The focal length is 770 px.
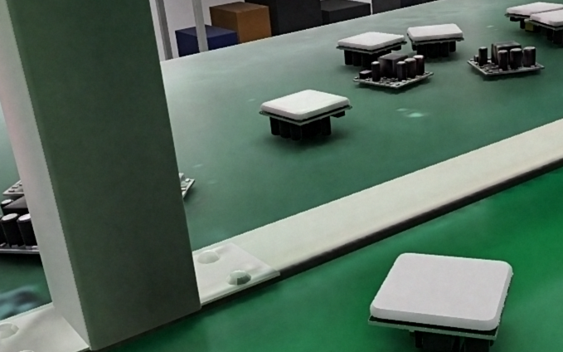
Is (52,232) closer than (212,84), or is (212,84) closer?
(52,232)

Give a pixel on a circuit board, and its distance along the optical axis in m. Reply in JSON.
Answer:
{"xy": [524, 61], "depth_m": 0.502}

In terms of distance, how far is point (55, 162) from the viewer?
8.60 inches

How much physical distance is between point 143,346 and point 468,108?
0.270 m

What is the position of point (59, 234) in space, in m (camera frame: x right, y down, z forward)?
(-0.066, 0.018, 0.230)

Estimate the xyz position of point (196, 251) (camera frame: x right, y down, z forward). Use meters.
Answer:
(-0.033, 0.030, 0.297)

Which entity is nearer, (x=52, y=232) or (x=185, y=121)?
(x=52, y=232)

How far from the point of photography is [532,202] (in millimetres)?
317

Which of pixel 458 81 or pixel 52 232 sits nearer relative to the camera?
pixel 52 232

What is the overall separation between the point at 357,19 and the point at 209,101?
0.274 metres

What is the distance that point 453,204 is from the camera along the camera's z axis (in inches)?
12.46

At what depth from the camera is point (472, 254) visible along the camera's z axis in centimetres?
28.0

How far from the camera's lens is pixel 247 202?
0.350 m

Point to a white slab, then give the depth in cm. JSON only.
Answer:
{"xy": [471, 287], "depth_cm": 21.9}

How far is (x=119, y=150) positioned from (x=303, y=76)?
0.341 meters

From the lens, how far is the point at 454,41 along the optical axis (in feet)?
1.871

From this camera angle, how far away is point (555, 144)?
0.364 meters

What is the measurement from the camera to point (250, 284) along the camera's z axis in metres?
0.268

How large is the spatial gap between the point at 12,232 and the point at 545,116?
28.0cm
